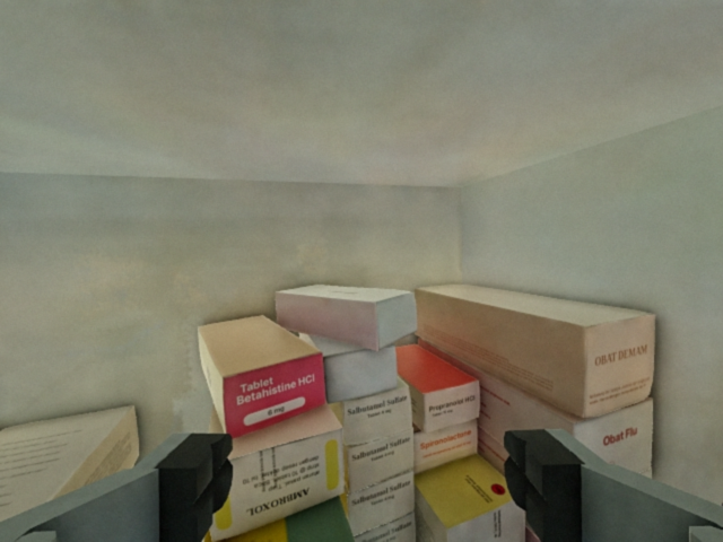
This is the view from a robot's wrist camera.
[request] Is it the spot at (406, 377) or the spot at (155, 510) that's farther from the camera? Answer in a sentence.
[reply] In this photo, of the spot at (406, 377) and the spot at (155, 510), the more distant one is the spot at (406, 377).
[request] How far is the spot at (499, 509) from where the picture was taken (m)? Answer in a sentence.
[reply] The camera is separated from the spot at (499, 509) by 0.212 metres.
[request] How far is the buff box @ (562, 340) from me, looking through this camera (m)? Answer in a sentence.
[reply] Seen from the camera, the buff box @ (562, 340) lies at a depth of 0.191 metres.
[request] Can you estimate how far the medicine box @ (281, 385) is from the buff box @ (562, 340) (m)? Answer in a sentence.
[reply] The distance from the buff box @ (562, 340) to the medicine box @ (281, 385) is 0.180 metres.
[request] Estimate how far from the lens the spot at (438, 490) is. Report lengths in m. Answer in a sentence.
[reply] Looking through the camera, the spot at (438, 490) is about 0.229 metres away.
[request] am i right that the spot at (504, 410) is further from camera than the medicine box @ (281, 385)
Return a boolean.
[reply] True
